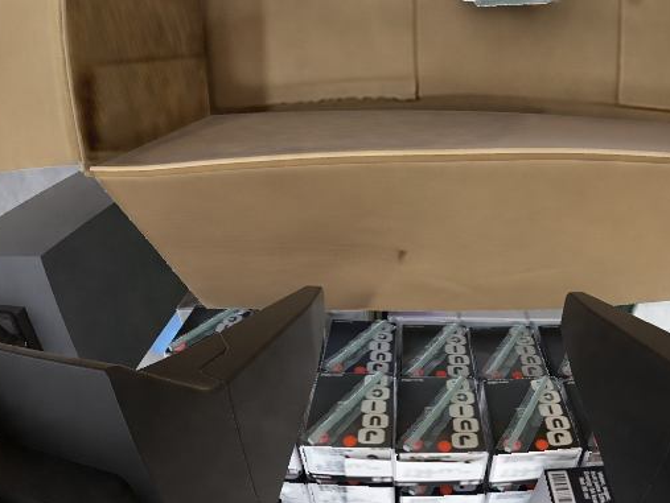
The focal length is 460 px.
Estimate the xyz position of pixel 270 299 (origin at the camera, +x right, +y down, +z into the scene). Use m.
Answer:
(-0.036, 0.026, 0.256)

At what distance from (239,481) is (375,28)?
0.247m

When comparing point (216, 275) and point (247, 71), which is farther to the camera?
point (247, 71)

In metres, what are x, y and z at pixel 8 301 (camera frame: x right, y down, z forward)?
(-0.253, 0.037, 0.294)

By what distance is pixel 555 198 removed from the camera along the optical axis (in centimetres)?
15.9

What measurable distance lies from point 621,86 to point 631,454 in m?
0.247

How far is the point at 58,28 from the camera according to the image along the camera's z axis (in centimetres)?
14.2

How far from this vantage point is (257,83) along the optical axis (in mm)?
271

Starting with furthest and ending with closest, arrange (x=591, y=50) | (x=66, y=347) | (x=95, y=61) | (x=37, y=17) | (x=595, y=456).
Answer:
(x=66, y=347), (x=591, y=50), (x=595, y=456), (x=95, y=61), (x=37, y=17)

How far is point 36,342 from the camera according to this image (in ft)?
0.992

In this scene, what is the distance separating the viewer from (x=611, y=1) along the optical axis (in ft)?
0.691

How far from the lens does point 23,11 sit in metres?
0.144

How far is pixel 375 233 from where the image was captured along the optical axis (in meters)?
0.188

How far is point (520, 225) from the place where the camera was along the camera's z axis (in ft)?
0.576

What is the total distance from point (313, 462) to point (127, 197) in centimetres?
16.1

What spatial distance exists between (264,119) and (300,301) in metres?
0.182

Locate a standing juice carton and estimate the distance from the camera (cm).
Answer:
(350, 419), 23.6 cm

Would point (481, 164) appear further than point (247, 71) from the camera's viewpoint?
No
